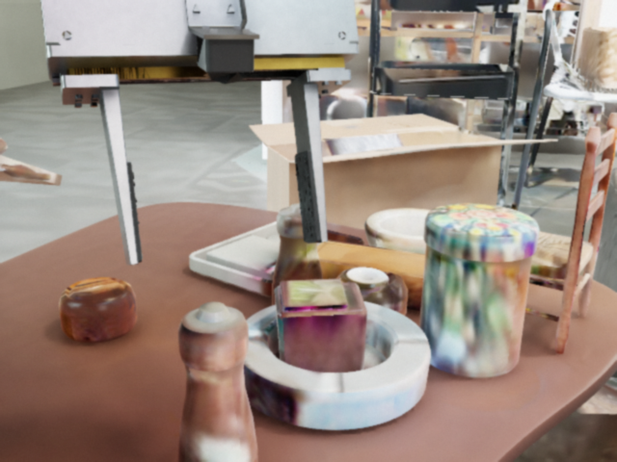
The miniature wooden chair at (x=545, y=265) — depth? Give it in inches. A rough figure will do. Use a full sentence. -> The distance from the camera to the miniature wooden chair at (x=545, y=265) comes out to 22 inches.
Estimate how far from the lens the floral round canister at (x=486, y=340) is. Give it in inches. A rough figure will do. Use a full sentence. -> The camera sees the floral round canister at (x=486, y=340) at a depth of 21 inches.
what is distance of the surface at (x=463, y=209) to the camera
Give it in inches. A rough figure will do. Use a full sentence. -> The surface at (x=463, y=209) sits 22 inches from the camera.
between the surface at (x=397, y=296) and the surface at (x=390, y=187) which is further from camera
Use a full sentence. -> Between the surface at (x=397, y=296) and the surface at (x=390, y=187), the more distant from the lens is the surface at (x=390, y=187).
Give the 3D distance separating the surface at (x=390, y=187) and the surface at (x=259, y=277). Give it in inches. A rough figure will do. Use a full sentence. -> The estimated distance from the surface at (x=259, y=277) to the surface at (x=390, y=187) is 41 inches.
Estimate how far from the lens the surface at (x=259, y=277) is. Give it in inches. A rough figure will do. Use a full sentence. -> The camera sees the surface at (x=259, y=277) at a depth of 27 inches.
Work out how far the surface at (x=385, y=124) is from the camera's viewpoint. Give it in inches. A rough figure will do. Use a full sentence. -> The surface at (x=385, y=124) sits 79 inches from the camera.
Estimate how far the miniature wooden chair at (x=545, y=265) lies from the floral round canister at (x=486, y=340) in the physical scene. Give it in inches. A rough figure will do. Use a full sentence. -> A string stretched from the floral round canister at (x=486, y=340) to the miniature wooden chair at (x=545, y=265) would measure 4 inches.
